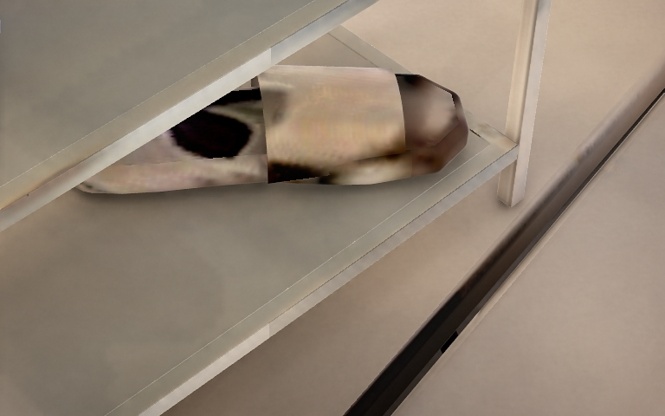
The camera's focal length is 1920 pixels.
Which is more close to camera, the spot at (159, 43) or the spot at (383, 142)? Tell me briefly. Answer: Closer: the spot at (159, 43)
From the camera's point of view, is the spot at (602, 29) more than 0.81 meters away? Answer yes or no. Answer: Yes.
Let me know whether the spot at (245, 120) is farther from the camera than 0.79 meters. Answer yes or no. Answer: Yes.
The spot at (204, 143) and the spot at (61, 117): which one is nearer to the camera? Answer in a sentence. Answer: It's the spot at (61, 117).
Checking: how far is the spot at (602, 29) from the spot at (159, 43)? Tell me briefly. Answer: Around 0.63 meters.
